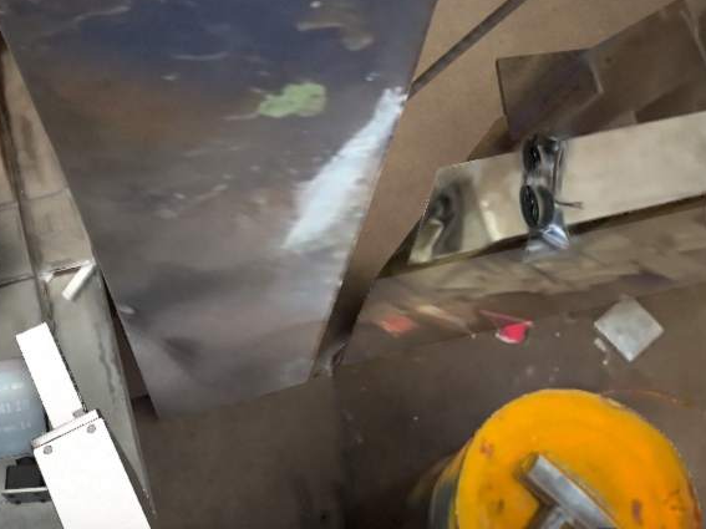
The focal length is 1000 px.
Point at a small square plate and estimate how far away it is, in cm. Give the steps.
Location: (631, 340)
Opposite edges: (610, 309), (646, 345)
Apparent span = sqrt((646 - 610)^2 + (345 - 309)^2) = 51 px
Physical span: about 7.8 cm
Depth = focal length * physical span / apparent span = 1000 * 7.8 / 51 = 152.9 cm
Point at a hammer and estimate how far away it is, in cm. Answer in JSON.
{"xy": [564, 504], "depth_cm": 107.7}
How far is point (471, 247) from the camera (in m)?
1.12
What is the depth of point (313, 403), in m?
1.48
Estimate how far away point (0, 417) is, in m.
0.65
